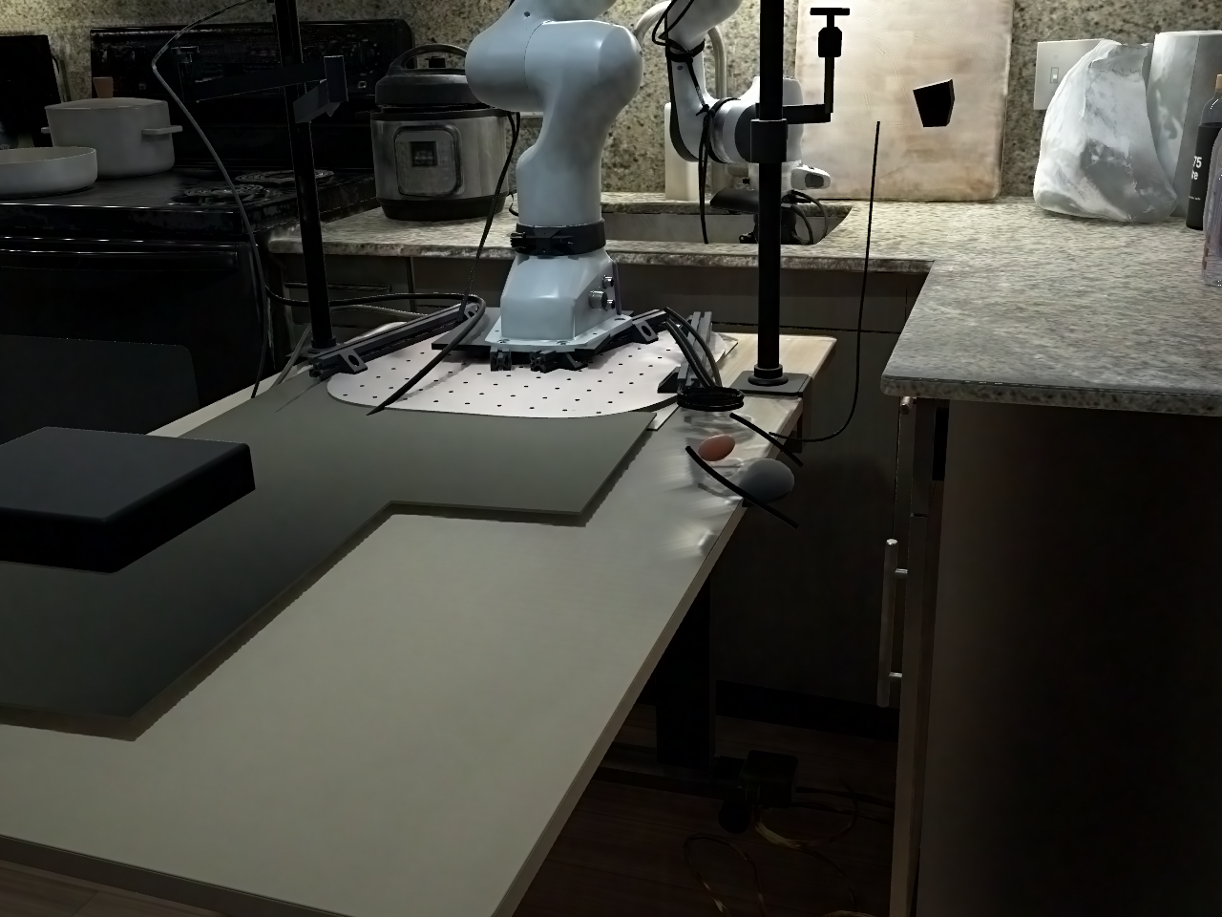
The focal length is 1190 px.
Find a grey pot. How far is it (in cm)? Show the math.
Location: (115, 138)
Edges: (110, 109), (114, 178)
Size in the image = √((114 − 110)² + (178 − 109)²) = 69 px
Real size ≈ 13.3 cm
Distance from the camera = focal length × real size / size in the image = 1190 × 13.3 / 69 = 229.4 cm
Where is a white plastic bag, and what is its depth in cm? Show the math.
Location: (1113, 154)
Edges: (1103, 218), (1116, 42)
Size in the image = √((1116 − 1103)² + (218 − 42)²) = 176 px
Real size ≈ 27.1 cm
Distance from the camera = focal length × real size / size in the image = 1190 × 27.1 / 176 = 183.2 cm
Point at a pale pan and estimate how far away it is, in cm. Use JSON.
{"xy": [38, 171], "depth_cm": 213.5}
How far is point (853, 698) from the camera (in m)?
1.964
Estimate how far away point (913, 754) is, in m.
1.312
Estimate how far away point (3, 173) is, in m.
2.111
